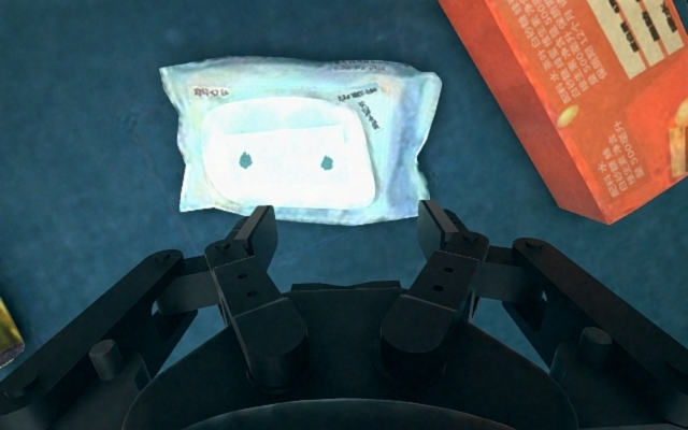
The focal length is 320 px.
Input: Find the distance between pixel (378, 353) and the camera.
Output: 66 millimeters.
Input: Tell me how far it is between pixel (88, 327) and pixel (552, 148).
Output: 260 millimeters.
Input: Quick one: depth of pixel (467, 51)?
Output: 240 millimeters.
Input: How far away does pixel (519, 352) sit from the point where this was shot?
Output: 301 millimeters.
